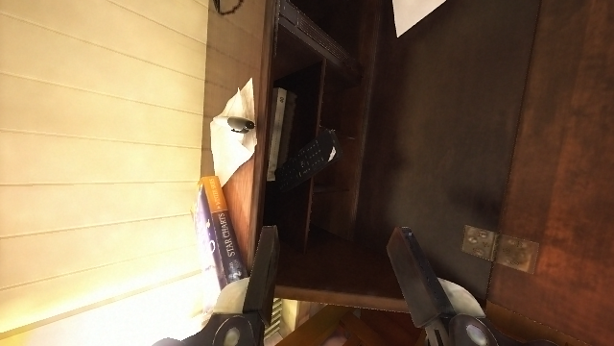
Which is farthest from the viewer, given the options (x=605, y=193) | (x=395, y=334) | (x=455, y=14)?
(x=395, y=334)

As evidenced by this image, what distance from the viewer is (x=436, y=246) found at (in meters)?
0.30

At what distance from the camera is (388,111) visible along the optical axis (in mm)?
365

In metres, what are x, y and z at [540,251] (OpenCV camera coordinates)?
(0.296, 0.099, 0.227)

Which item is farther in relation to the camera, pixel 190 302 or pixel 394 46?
pixel 190 302

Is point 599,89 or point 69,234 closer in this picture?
point 599,89

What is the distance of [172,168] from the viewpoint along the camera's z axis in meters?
0.41

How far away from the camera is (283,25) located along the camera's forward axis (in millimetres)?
252

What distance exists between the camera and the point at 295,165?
32.2cm

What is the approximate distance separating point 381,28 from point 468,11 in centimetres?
14.7

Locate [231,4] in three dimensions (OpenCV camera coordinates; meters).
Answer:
(-0.128, -0.287, 0.305)

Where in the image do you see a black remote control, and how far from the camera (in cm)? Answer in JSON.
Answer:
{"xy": [328, 147], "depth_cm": 26.8}

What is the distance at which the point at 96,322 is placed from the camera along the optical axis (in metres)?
0.35

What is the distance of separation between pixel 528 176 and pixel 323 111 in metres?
0.39

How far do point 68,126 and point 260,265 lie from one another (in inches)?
18.49

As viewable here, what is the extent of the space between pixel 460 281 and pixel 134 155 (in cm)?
63.6

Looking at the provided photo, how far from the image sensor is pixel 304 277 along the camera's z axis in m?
0.28

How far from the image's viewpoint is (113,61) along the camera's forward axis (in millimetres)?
334
